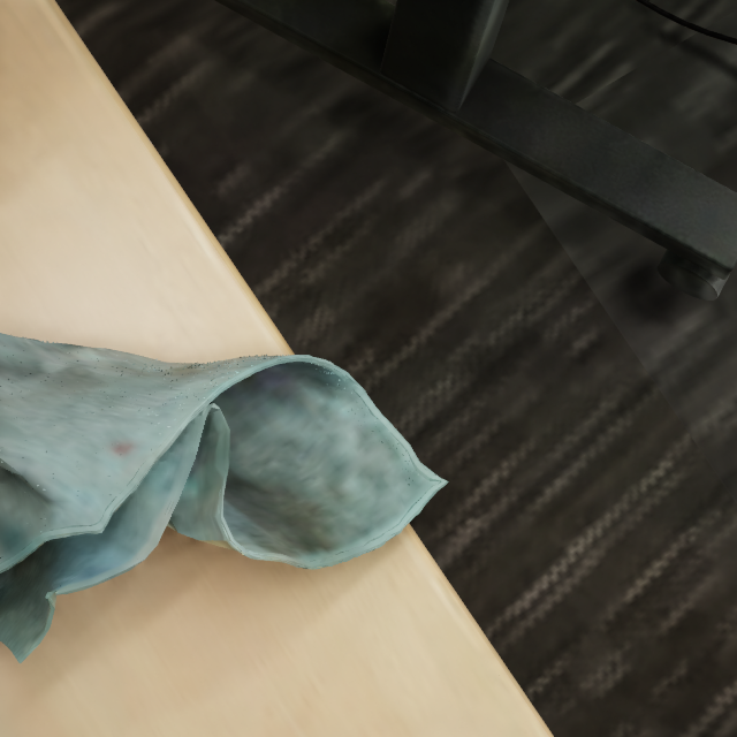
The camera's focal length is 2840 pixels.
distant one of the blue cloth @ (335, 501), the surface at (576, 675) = the surface at (576, 675)
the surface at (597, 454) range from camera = 7.7 feet
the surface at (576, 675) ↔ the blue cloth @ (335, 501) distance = 3.4 feet
